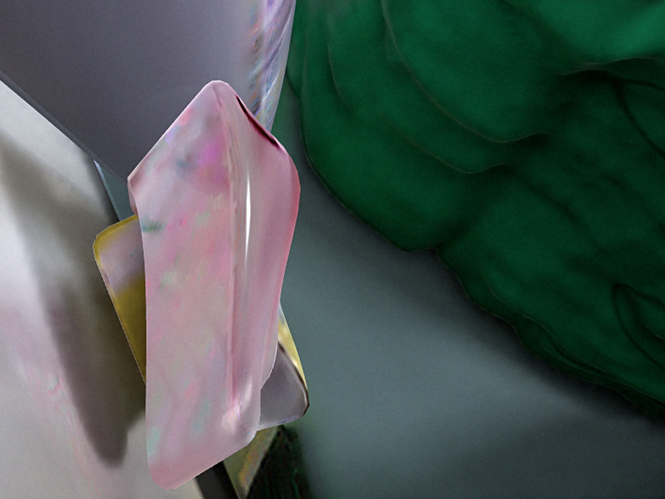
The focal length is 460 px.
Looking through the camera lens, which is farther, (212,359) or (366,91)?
(366,91)

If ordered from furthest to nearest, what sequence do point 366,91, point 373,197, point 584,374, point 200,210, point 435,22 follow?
point 584,374, point 373,197, point 366,91, point 435,22, point 200,210

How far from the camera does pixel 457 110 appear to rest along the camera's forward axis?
0.612ft

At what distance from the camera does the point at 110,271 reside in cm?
14.3

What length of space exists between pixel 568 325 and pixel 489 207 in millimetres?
74

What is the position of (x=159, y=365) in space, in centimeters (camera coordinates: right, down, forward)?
(-4.1, 2.7, 10.7)

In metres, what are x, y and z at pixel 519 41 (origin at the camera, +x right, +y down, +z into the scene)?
(0.063, -0.071, 0.164)

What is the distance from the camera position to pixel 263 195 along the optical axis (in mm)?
101

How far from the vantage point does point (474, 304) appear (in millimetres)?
285

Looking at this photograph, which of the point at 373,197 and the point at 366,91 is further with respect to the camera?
the point at 373,197

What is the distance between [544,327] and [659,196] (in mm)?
95

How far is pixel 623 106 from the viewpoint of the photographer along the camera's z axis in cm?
17.6

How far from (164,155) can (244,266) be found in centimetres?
3.2

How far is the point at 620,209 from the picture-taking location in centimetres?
20.1

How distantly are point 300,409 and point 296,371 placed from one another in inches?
0.47

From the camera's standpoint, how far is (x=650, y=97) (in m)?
0.17

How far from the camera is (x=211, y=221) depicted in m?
0.10
